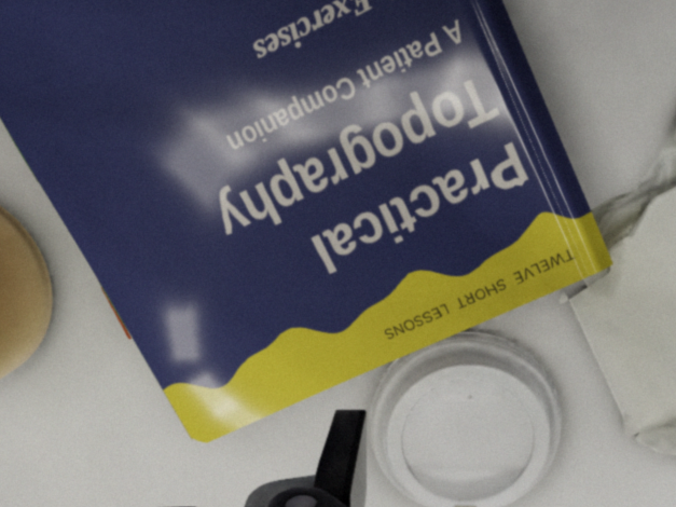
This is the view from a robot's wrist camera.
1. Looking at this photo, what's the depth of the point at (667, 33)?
27.4 cm.
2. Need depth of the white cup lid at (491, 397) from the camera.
29.8 cm.
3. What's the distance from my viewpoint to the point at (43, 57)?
26.4 cm.
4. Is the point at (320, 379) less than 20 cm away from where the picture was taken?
No.
